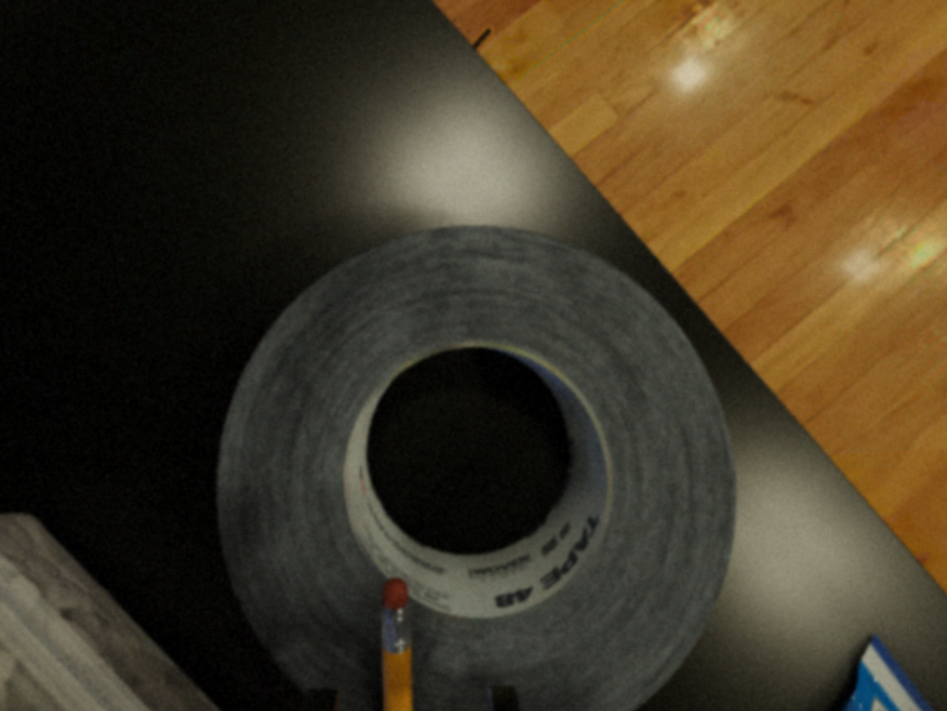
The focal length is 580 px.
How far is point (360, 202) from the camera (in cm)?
23.3
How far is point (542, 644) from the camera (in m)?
0.167
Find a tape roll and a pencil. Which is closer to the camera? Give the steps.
Tape roll: pixel (618, 359), depth ≈ 17.7 cm
Pencil: pixel (400, 677), depth ≈ 15.2 cm
Comparison: 15.2 < 17.7
Closer: pencil
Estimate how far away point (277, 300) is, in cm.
22.8
